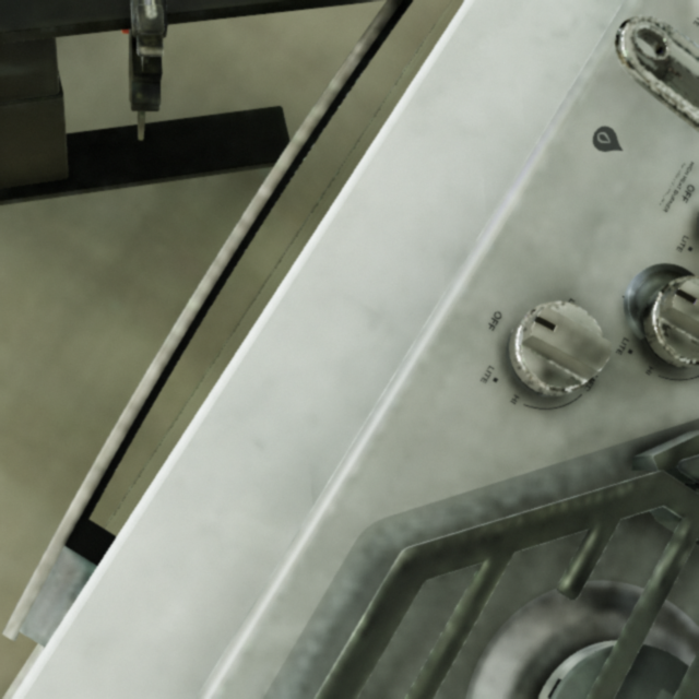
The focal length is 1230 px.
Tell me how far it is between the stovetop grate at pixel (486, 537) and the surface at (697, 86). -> 207 millimeters
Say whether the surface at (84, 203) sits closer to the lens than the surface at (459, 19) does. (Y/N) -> N
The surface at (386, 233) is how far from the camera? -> 586 millimeters
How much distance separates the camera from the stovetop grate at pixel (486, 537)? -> 528 millimeters
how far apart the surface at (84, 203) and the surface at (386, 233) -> 982 millimeters
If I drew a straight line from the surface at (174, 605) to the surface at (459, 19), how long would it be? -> 313 millimeters
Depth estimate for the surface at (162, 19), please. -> 736 millimeters
